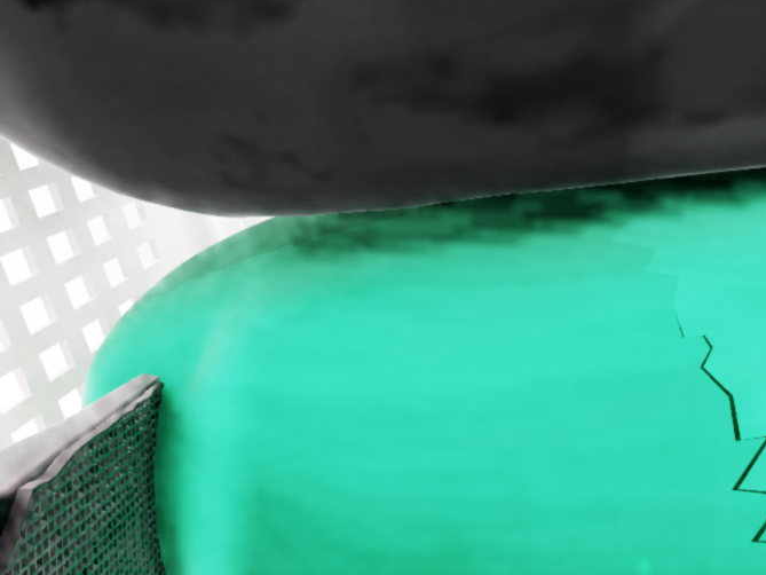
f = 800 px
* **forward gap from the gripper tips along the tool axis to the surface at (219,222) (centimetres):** 6.8
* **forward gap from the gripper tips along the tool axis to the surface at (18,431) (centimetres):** 3.6
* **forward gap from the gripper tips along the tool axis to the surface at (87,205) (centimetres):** 4.5
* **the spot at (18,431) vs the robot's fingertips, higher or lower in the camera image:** lower
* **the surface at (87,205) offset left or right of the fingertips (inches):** left 3.0
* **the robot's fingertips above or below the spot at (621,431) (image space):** above
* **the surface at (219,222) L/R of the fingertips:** left
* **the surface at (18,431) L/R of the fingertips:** left
